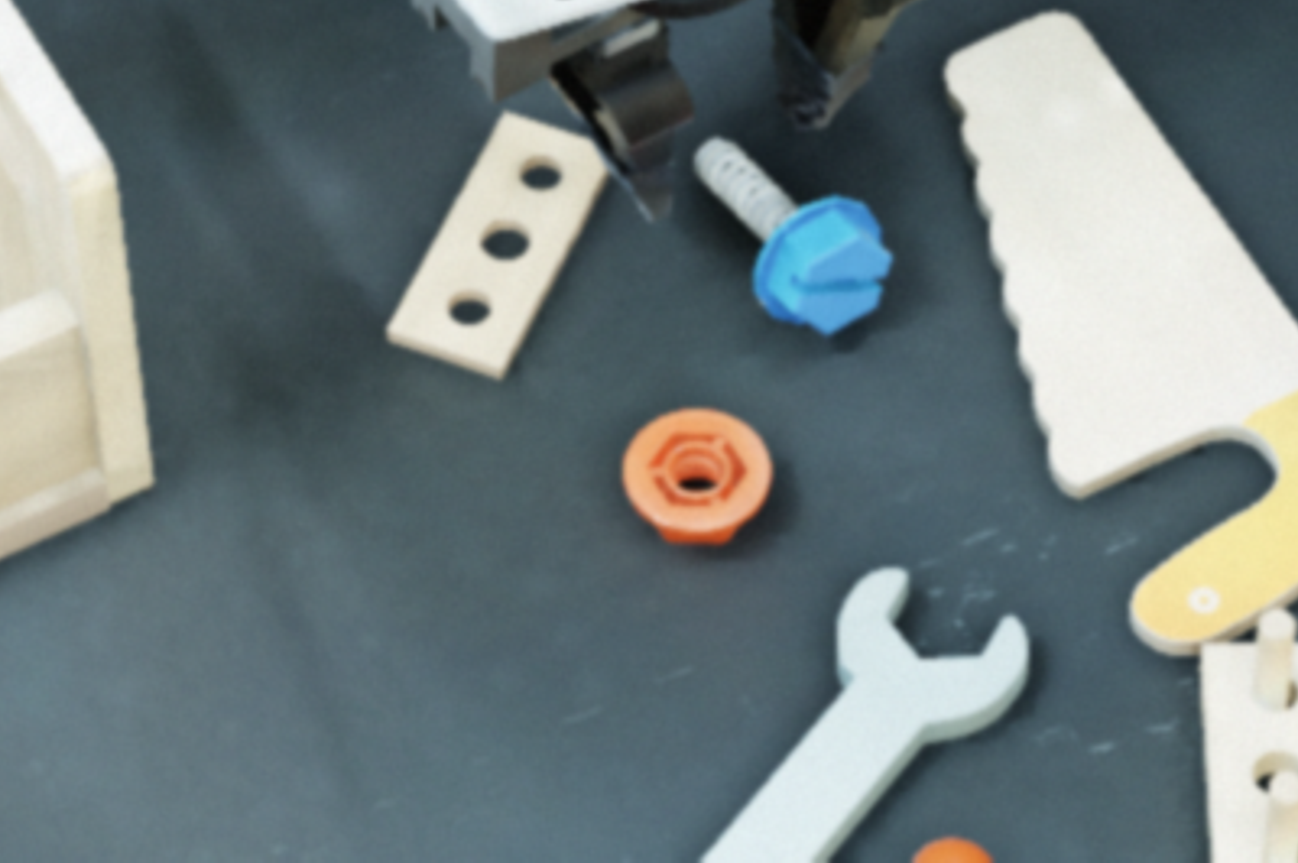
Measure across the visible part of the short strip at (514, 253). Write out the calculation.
Real span ≈ 3.0 cm
Opposite edges: (447, 218), (555, 275)
Span in pixels = √((555 − 447)² + (275 − 218)²) = 122 px
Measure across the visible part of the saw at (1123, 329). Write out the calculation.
Real span ≈ 6.3 cm
Opposite edges: (1031, 379), (1252, 261)
Span in pixels = √((1252 − 1031)² + (379 − 261)²) = 251 px
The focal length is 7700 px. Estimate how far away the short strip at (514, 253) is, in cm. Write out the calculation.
Depth = focal length × real span / span in pixels = 7700 × 3.0 / 122 = 189.3 cm
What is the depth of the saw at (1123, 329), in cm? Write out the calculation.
Depth = focal length × real span / span in pixels = 7700 × 6.3 / 251 = 193.3 cm
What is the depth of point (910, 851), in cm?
174.2
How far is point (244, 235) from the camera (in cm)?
185.8
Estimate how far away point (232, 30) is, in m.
1.896
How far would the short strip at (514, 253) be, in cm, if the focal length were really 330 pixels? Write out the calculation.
Depth = focal length × real span / span in pixels = 330 × 3.0 / 122 = 8.1 cm
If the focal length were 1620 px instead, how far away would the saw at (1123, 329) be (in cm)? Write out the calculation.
Depth = focal length × real span / span in pixels = 1620 × 6.3 / 251 = 40.7 cm
